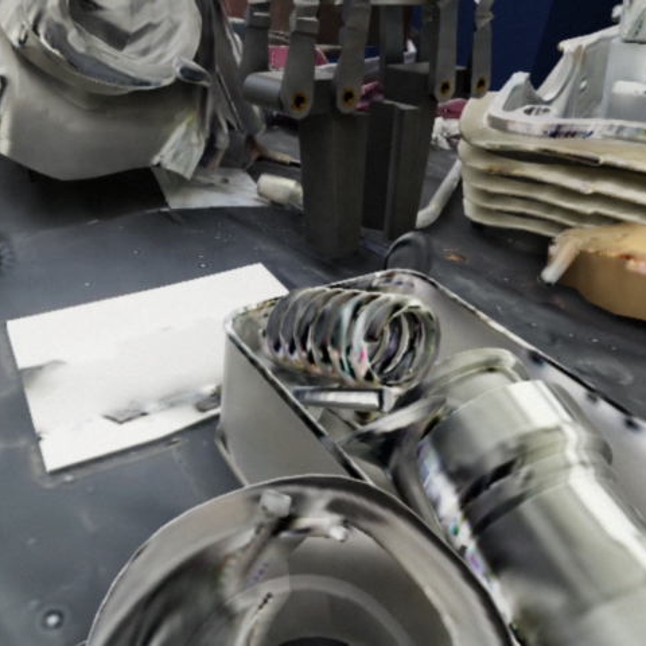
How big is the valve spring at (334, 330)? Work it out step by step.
Actual size ≈ 4.1 cm
Edge pixels: (267, 317), (438, 352)
Apparent size = √((438 - 267)² + (352 - 317)²) = 175 px
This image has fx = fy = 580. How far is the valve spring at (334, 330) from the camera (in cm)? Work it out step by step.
Distance from the camera = focal length × actual size / apparent size = 580 × 4.1 / 175 = 13.6 cm
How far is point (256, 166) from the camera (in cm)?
35.0
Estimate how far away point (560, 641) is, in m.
0.09
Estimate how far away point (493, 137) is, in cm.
24.9
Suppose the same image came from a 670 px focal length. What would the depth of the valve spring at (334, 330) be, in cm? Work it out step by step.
Distance from the camera = focal length × actual size / apparent size = 670 × 4.1 / 175 = 15.7 cm
